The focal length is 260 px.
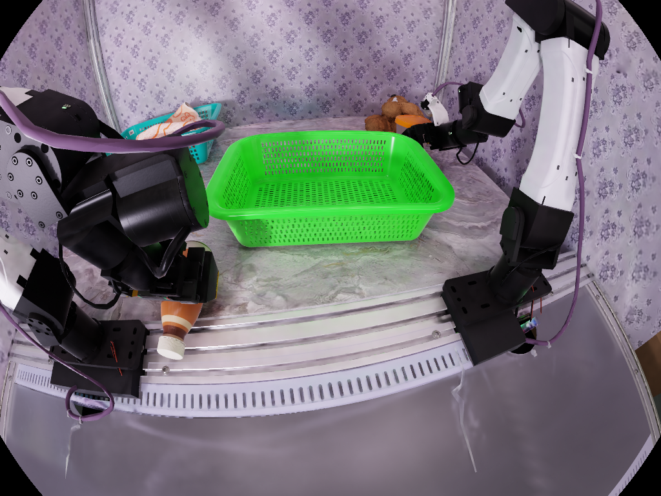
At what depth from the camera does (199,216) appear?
0.163 metres

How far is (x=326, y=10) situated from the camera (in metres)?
0.577

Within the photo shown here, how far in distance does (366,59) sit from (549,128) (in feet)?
2.419

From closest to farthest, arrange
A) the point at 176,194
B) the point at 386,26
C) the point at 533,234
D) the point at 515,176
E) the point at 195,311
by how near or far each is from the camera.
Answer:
the point at 176,194 → the point at 533,234 → the point at 195,311 → the point at 515,176 → the point at 386,26

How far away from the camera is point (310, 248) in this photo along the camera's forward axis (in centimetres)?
40.6

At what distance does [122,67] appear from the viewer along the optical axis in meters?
0.528

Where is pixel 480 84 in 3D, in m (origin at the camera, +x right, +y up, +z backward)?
(0.301, 0.327, -0.393)

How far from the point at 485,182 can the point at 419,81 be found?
0.507m

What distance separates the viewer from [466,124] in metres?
0.395

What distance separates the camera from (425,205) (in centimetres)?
32.7

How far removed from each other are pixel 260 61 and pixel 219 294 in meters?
0.739

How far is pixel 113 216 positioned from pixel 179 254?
0.346 feet

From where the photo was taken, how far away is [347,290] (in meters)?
0.354

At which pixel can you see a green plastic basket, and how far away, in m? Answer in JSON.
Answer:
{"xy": [390, 196], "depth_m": 0.503}

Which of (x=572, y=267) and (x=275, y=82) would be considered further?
(x=275, y=82)

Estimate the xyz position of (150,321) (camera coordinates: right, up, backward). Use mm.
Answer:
(-261, -107, -306)

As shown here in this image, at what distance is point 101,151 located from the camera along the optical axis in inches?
3.08

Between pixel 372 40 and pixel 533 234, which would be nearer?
pixel 533 234
